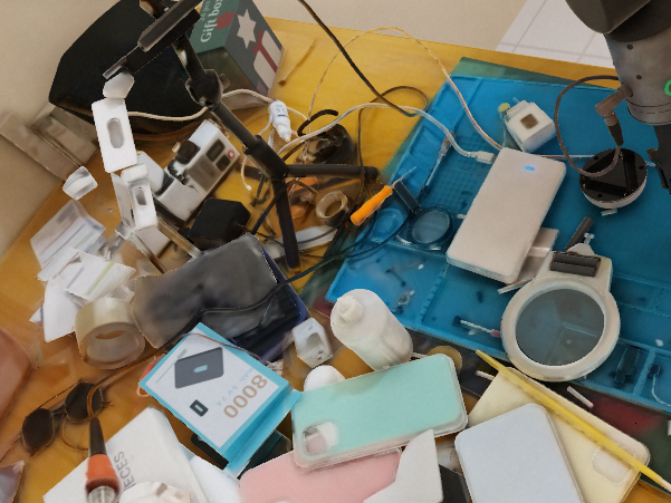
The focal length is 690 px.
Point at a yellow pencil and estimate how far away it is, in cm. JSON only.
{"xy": [520, 381], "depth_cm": 65.1}
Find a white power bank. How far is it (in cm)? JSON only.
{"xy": [483, 243], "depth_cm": 71.9}
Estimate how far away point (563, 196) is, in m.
0.743
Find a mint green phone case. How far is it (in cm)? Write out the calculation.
Pixel: (377, 400)
Opposite edges: (292, 433), (459, 389)
Span in pixels = sqrt((459 - 292)^2 + (433 - 389)^2) = 173 px
Actual span: about 17.5 cm
Depth = focal length * actual span / span in pixels = 690 * 17.5 / 173 = 69.8 cm
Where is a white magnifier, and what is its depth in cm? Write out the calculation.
Pixel: (558, 331)
Opposite edges: (524, 373), (611, 261)
Span in pixels = sqrt((611 - 524)^2 + (373 - 261)^2) = 142 px
Actual span: about 13.7 cm
Depth = focal length * actual span / span in pixels = 690 * 13.7 / 142 = 66.6 cm
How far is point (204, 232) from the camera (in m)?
0.913
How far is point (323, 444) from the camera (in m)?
0.679
